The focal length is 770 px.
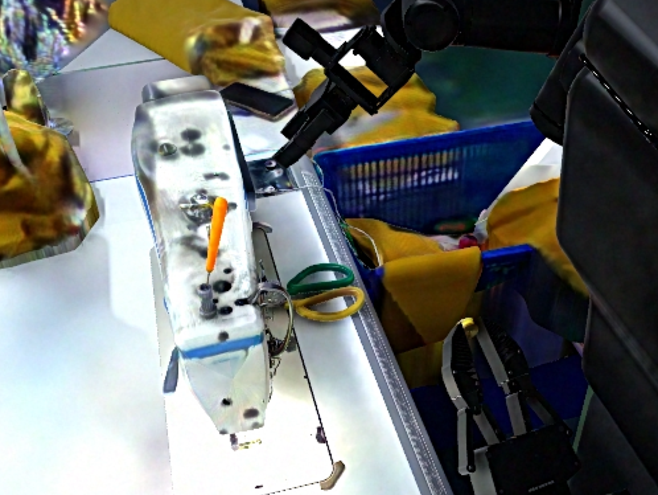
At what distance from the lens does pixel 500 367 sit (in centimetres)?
68.9

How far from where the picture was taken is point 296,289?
107.8cm

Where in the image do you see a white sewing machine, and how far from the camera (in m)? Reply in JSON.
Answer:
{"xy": [200, 164], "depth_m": 0.944}

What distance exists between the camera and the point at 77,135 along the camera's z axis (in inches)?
57.99

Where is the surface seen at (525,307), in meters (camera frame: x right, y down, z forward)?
(0.384, 0.118, 1.495)

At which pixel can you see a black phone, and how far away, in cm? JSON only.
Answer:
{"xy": [255, 102], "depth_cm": 152.0}

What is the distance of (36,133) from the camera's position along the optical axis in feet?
4.236

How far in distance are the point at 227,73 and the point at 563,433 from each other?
3.842 feet

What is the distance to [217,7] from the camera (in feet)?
6.181

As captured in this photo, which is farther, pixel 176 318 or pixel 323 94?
pixel 323 94

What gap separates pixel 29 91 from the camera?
140.3cm

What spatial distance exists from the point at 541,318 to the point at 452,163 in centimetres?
48.1

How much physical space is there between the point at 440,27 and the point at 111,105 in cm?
79.8

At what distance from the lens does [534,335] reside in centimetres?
155.7

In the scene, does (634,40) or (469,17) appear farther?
(469,17)

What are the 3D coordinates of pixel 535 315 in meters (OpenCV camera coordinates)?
(0.372, 0.122, 1.374)

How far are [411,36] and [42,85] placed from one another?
0.942m

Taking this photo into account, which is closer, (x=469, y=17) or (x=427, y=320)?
(x=469, y=17)

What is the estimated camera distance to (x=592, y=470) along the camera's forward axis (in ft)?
2.862
